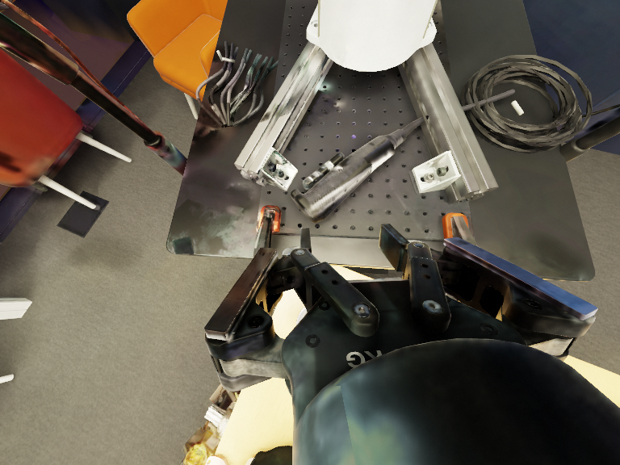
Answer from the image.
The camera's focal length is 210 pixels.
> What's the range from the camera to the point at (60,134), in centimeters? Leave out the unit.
105.2
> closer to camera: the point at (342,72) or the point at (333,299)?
point at (333,299)
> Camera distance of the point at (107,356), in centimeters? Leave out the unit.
111.7
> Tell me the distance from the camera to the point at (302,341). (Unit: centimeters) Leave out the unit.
7.2
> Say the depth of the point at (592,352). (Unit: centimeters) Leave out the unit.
102.0
